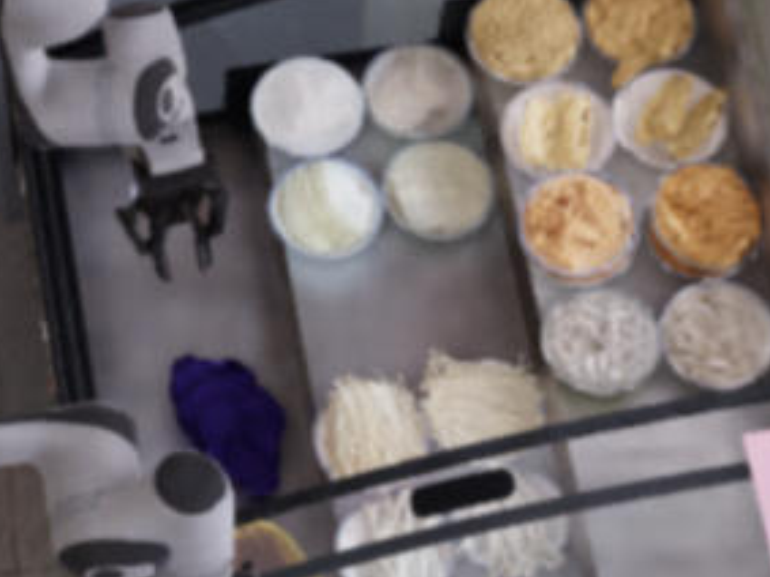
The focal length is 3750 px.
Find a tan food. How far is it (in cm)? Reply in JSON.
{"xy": [529, 20], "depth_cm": 452.8}
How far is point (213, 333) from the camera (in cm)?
461.3
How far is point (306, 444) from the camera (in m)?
4.54
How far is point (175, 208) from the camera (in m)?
4.38
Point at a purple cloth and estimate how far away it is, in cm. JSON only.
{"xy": [210, 415], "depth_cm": 450.5}
